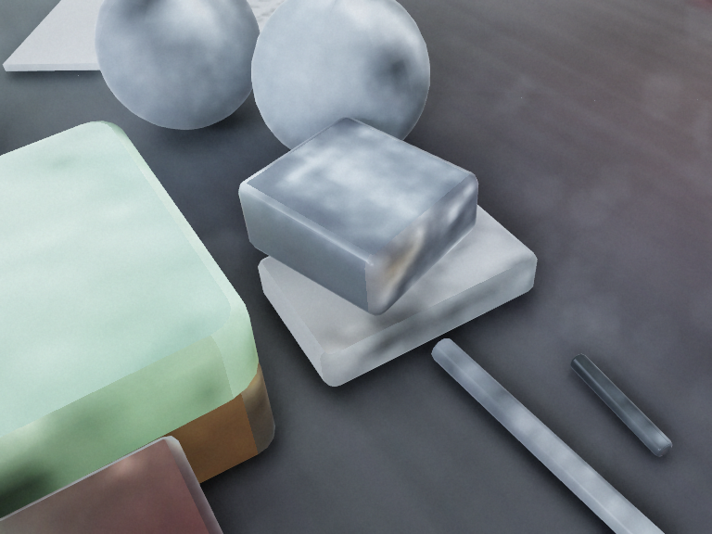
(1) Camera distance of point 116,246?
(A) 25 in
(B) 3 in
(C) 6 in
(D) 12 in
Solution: C
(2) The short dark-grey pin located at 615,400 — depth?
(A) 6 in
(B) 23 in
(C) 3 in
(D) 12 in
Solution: A
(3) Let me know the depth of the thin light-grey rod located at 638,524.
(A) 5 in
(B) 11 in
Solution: A
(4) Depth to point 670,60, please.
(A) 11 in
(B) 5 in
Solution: A
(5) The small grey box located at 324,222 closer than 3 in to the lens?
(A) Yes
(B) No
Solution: B
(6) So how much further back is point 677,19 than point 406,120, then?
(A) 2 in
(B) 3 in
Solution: B
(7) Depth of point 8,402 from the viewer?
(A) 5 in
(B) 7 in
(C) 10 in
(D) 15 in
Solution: A
